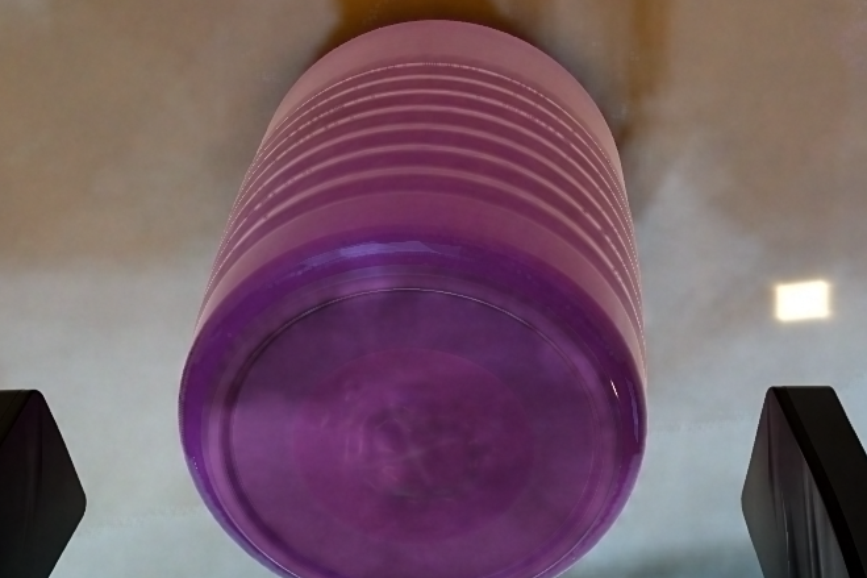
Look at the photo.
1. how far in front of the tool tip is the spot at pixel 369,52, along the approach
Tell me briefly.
About 2.2 inches, forward only.
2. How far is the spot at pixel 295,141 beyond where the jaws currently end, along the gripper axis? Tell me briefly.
1.0 inches more.
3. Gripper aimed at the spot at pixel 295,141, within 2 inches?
yes
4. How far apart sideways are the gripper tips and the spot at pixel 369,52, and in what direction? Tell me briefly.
Best guess: 0.5 inches to the left.
